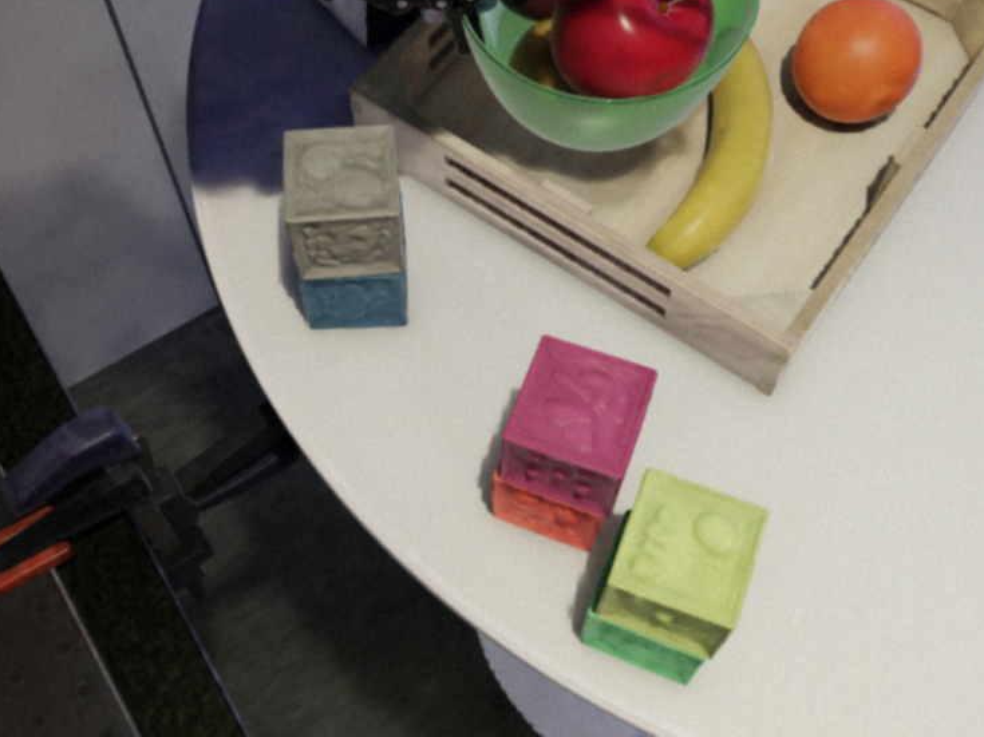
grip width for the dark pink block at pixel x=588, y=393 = 5.5 cm
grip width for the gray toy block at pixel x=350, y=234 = 5.5 cm
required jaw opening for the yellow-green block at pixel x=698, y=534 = 5.3 cm
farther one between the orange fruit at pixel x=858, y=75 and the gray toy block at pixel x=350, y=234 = the orange fruit
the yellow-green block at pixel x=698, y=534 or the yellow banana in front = the yellow-green block
